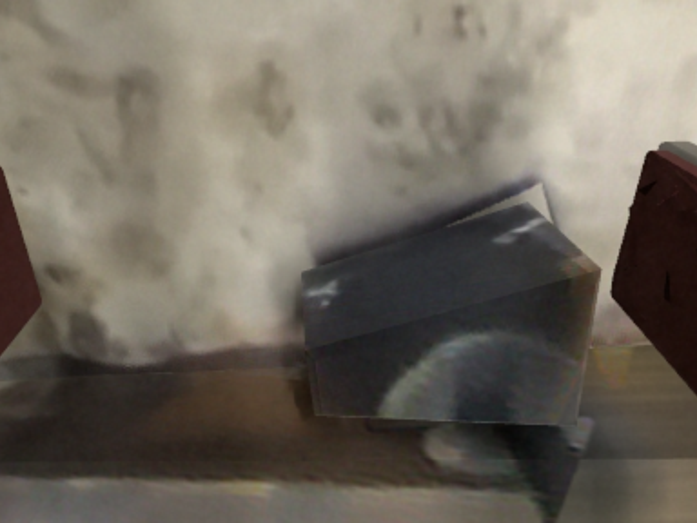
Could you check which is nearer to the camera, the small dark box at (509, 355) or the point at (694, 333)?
point at (694, 333)

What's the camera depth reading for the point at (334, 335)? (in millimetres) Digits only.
99

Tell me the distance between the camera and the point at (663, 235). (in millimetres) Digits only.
69

